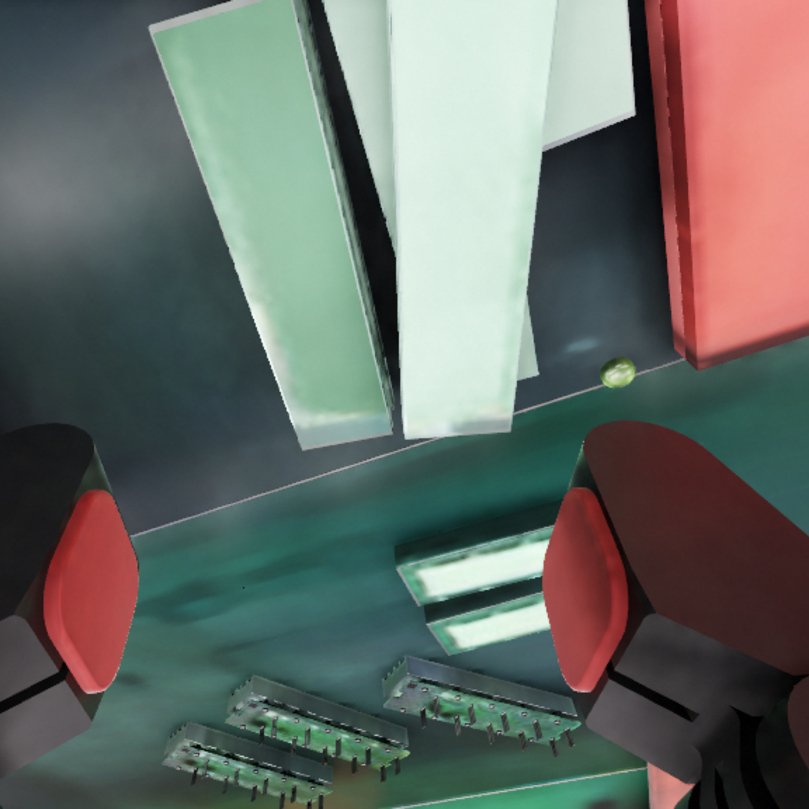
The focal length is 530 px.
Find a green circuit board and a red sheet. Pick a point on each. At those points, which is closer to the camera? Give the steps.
Green circuit board: at (292, 726), depth ~ 43.2 cm
Red sheet: at (655, 27), depth ~ 17.6 cm
Depths: 17.6 < 43.2
Closer: red sheet
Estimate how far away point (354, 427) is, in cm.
23.4
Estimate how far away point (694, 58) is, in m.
0.167
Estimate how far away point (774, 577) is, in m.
0.082
